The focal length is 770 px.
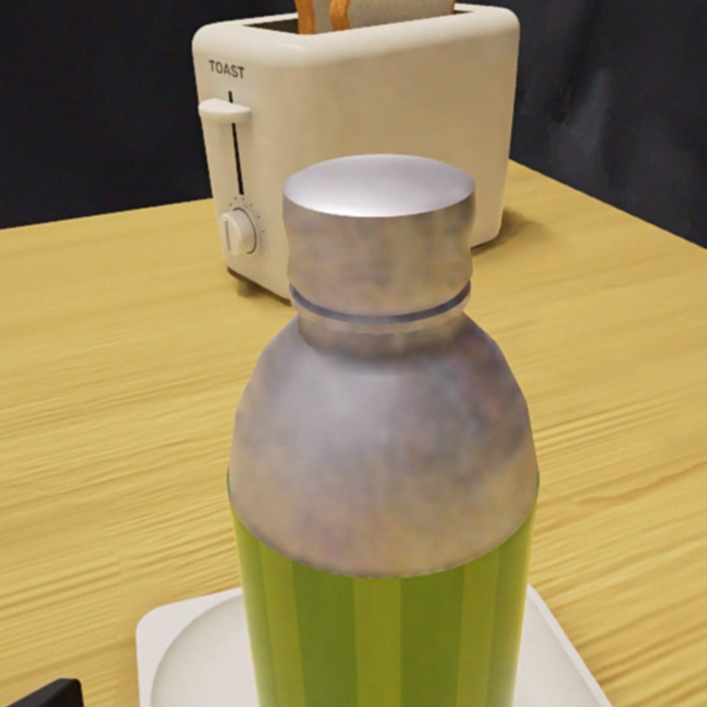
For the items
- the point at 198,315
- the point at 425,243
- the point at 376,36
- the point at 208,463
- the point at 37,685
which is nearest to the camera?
the point at 425,243

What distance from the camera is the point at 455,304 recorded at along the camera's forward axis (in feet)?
0.413

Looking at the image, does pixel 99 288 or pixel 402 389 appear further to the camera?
pixel 99 288

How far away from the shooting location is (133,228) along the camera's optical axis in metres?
0.635

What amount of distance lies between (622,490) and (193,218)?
44.0 centimetres

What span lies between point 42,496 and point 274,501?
9.83 inches

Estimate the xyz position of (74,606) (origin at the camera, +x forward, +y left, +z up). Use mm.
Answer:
(289, 105, -95)

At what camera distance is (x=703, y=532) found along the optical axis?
31.2 cm

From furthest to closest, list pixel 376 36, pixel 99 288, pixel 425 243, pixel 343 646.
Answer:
pixel 99 288 > pixel 376 36 > pixel 343 646 > pixel 425 243

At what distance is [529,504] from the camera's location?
0.462 feet

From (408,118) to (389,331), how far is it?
14.94 inches

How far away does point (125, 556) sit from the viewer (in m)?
0.311

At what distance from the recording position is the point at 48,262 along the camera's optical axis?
1.893ft

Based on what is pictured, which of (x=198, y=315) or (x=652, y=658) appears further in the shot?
(x=198, y=315)

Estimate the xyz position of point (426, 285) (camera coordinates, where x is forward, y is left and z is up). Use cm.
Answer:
(12.0, -1.1, 1.1)

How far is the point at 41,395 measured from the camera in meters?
0.417

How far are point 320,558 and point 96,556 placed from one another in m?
0.212

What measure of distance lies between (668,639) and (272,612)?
18.3cm

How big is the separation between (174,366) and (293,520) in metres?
0.324

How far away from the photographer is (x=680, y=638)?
0.878ft

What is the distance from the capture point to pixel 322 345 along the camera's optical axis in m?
0.129

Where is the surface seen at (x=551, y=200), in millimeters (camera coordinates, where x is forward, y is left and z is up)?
(667, -171, 133)

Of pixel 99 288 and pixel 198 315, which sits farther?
pixel 99 288
